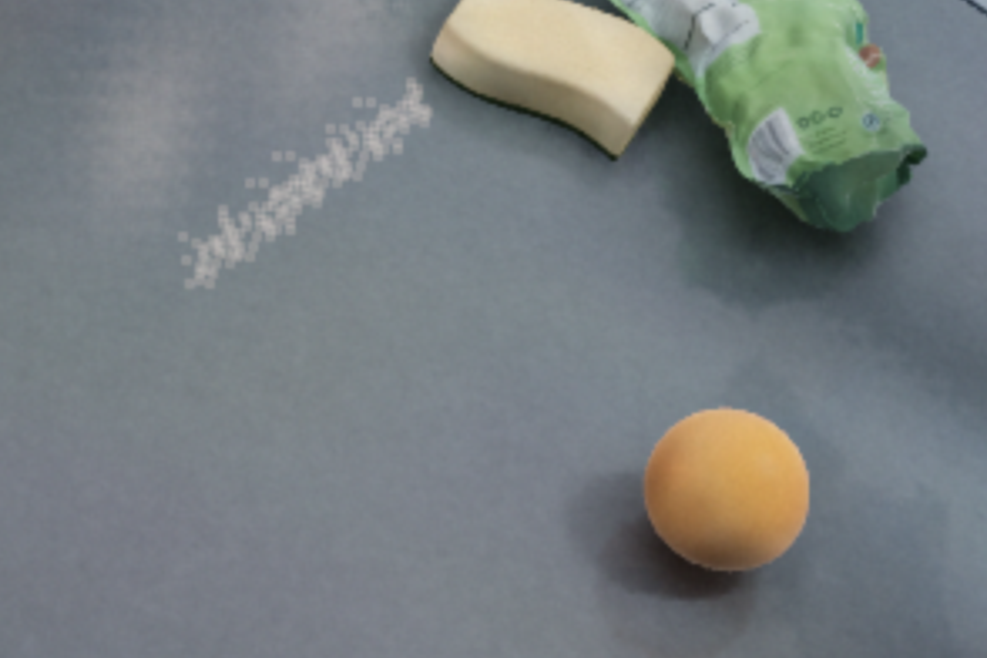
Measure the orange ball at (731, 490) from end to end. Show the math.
Real size ≈ 6.7 cm
Endpoints: (645, 490), (808, 490)
Apparent size = 808 - 645 = 163 px
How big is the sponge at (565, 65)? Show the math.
Real size ≈ 10.9 cm
Endpoints: (452, 13), (654, 106)
Apparent size = √((654 - 452)² + (106 - 13)²) = 222 px
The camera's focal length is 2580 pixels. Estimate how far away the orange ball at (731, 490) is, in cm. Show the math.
Depth = focal length × real size / apparent size = 2580 × 6.7 / 163 = 106.0 cm
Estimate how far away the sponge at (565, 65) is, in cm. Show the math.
Depth = focal length × real size / apparent size = 2580 × 10.9 / 222 = 126.7 cm
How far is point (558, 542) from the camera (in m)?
1.071
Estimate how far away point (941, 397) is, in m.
1.217
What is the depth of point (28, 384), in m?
1.039
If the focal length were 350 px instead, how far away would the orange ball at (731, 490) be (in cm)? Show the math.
Depth = focal length × real size / apparent size = 350 × 6.7 / 163 = 14.4 cm
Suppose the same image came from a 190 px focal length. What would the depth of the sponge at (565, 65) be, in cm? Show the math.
Depth = focal length × real size / apparent size = 190 × 10.9 / 222 = 9.3 cm
